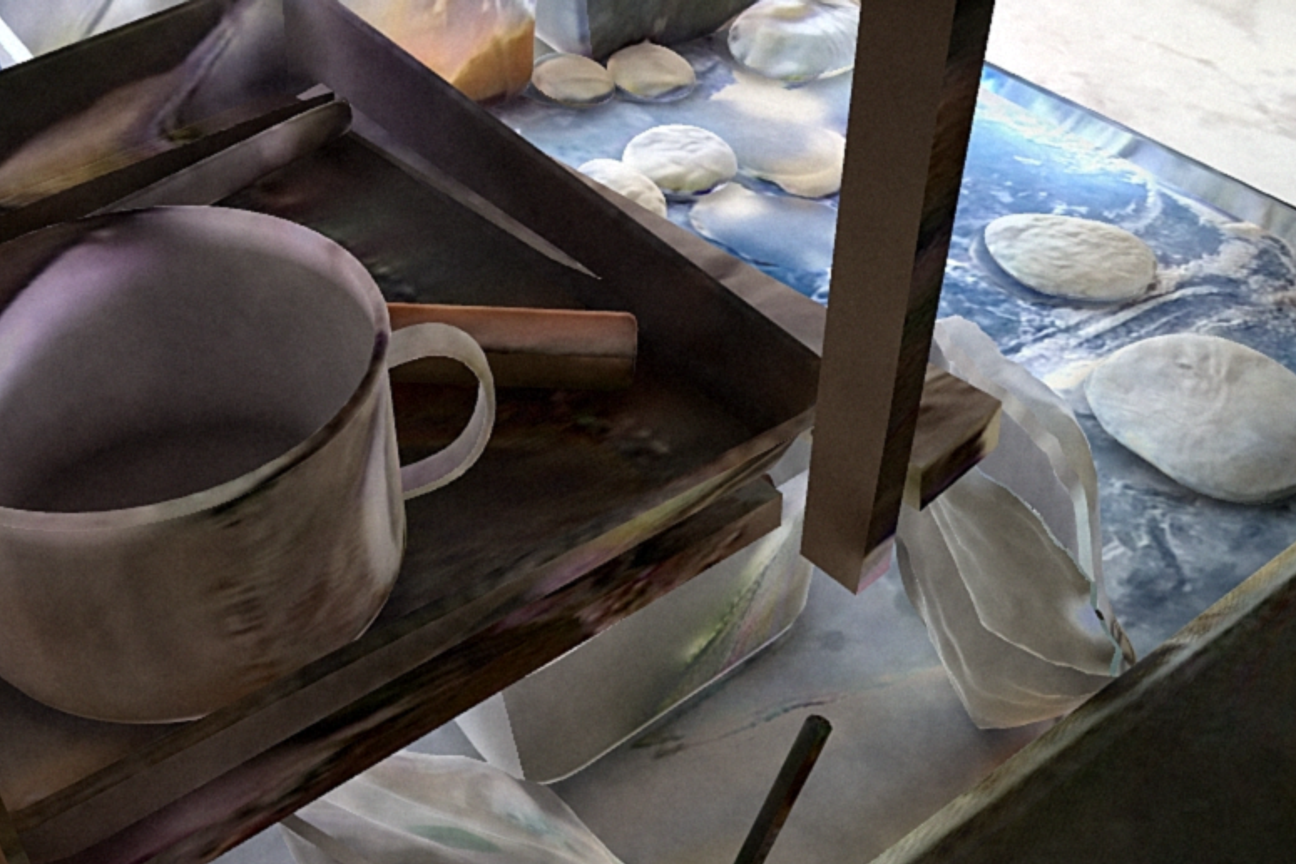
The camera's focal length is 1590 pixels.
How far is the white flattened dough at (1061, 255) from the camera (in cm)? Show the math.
Real span ~ 11.0 cm
Edges: (986, 245), (1156, 269)
Apparent span = sqrt((1156 - 986)**2 + (269 - 245)**2) = 172 px
Depth = focal length * real span / apparent span = 1590 * 11.0 / 172 = 101.7 cm
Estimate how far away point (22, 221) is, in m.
0.581
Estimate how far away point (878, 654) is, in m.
0.813
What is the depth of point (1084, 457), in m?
0.624
